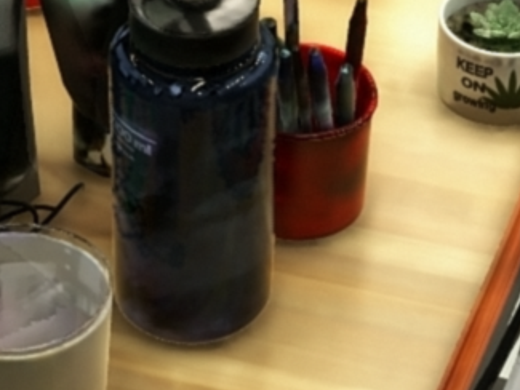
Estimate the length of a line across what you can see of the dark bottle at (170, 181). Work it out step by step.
True size ≈ 8.8 cm
Endpoints: (112, 181), (275, 181)
Size in pixels = 275 − 112 = 163 px
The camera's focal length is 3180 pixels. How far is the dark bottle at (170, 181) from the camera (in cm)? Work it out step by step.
Depth = focal length × true size ÷ size in pixels = 3180 × 8.8 ÷ 163 = 171.7 cm
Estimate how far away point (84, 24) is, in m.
1.81
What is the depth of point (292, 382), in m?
1.74
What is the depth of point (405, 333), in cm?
177.7
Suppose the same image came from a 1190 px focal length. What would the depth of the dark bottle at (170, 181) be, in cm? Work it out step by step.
Depth = focal length × true size ÷ size in pixels = 1190 × 8.8 ÷ 163 = 64.2 cm
